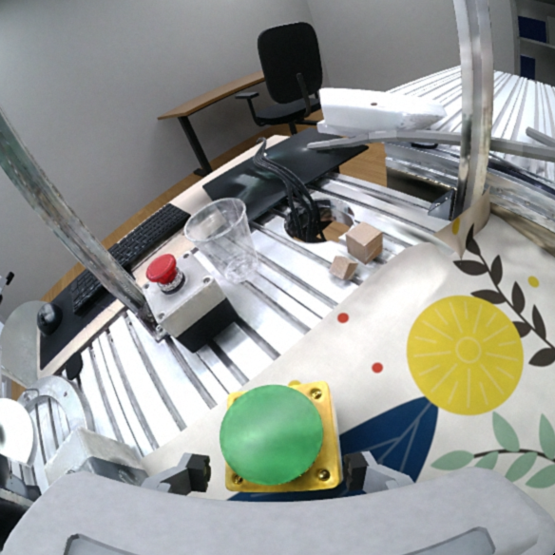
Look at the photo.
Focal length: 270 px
i need the depth for the spot at pixel (160,512)
(A) 12.5 cm
(B) 7.0 cm
(C) 3.9 cm
Answer:
B
i need the depth for the black keyboard at (159,224)
(A) 47.8 cm
(B) 72.4 cm
Answer:
A
i need the depth for the green push button box at (270,436)
(A) 6.3 cm
(B) 13.0 cm
Answer:
B
i need the depth for the spot at pixel (342,288)
(A) 29.4 cm
(B) 65.0 cm
(C) 96.6 cm
(D) 43.7 cm
Answer:
A
i need the depth for the emergency stop button box at (187,291)
(A) 56.1 cm
(B) 11.8 cm
(C) 25.8 cm
(D) 5.4 cm
Answer:
C
i need the depth for the clear plastic cup at (214,227)
(A) 33.9 cm
(B) 48.6 cm
(C) 69.5 cm
Answer:
A
I need to know: is the larger wooden block at (360,239) over 18 cm from the camera?
(A) Yes
(B) No
Answer:
A
The mouse at (50,318) or the spot at pixel (157,452), farther from camera?
(A) the mouse at (50,318)
(B) the spot at pixel (157,452)
Answer:
A
